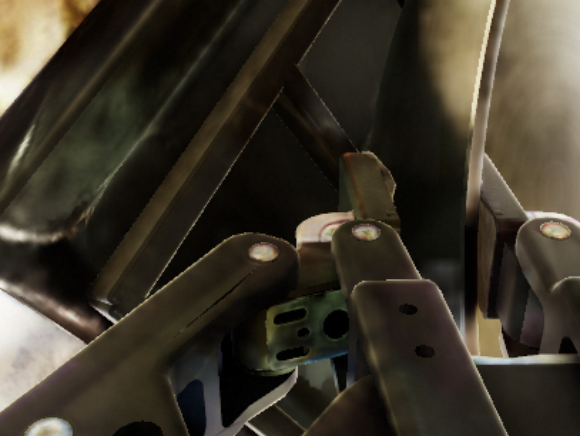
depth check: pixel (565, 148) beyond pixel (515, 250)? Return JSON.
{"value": true}

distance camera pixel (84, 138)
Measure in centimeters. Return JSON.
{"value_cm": 16.4}

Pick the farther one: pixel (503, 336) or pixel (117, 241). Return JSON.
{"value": "pixel (117, 241)"}

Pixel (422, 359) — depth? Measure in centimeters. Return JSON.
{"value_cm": 8.7}

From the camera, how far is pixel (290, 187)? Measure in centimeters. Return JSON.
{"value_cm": 25.9}

